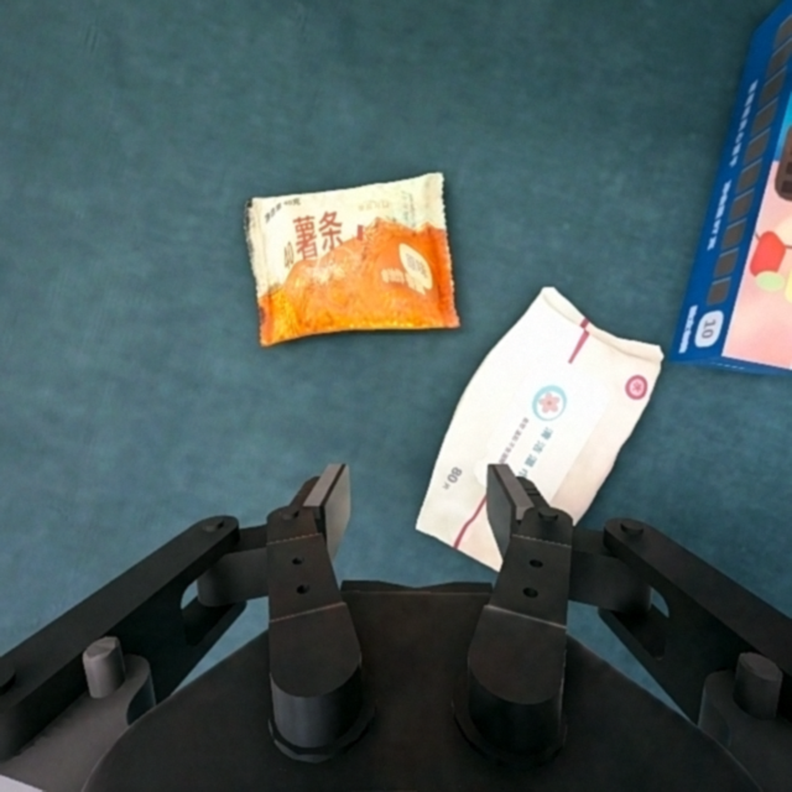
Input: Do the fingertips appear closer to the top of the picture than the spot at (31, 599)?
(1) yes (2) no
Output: 1
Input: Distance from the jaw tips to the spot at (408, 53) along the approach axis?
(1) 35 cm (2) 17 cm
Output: 2
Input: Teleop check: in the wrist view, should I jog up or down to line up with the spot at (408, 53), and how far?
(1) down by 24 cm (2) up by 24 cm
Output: 2
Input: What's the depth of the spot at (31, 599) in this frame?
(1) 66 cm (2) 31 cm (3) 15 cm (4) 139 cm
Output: 2
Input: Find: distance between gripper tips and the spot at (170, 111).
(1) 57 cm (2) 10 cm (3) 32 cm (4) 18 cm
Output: 3
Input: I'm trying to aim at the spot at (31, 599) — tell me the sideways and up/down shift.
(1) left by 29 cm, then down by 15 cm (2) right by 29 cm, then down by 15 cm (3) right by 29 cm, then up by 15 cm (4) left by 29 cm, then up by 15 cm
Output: 1
